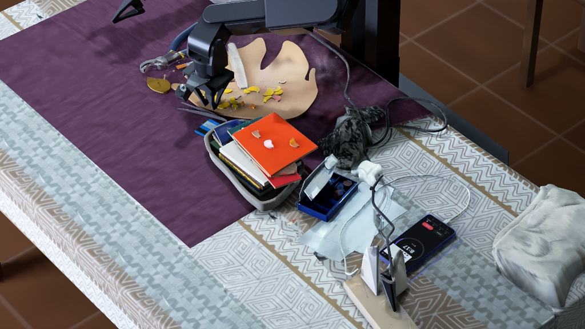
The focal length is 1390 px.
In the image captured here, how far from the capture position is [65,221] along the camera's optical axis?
2.92 meters

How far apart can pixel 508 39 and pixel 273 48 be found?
1.47 metres

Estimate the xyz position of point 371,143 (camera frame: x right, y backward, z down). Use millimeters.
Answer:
(174, -3077, -48)

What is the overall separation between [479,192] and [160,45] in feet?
2.95

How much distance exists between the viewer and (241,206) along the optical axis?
2944 millimetres

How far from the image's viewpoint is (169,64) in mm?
3315

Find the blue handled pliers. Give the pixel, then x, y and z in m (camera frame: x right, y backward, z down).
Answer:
[153, 63], at (-0.331, -3.298, -0.240)

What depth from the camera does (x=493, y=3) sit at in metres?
4.75

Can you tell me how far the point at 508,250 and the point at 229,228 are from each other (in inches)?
22.75

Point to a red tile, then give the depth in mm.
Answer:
(279, 181), 2912 mm

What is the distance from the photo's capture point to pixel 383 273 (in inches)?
105.53

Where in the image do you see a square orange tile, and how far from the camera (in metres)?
[283, 135], 3.007 metres

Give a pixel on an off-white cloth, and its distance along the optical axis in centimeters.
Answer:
(539, 263), 273.6 centimeters

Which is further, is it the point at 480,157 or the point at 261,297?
the point at 480,157

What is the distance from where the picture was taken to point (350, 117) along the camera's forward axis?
3.07m

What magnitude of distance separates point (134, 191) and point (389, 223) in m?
0.56

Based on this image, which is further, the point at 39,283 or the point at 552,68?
the point at 552,68

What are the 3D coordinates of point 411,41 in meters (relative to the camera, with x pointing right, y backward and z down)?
(0.395, -4.599, -0.406)

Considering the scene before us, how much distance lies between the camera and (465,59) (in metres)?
4.52

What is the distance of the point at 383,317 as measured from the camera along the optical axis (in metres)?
2.67

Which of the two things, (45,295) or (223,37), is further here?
(45,295)

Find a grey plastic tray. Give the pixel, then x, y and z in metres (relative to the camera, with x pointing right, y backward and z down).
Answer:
[262,205], at (-0.063, -2.911, 0.087)
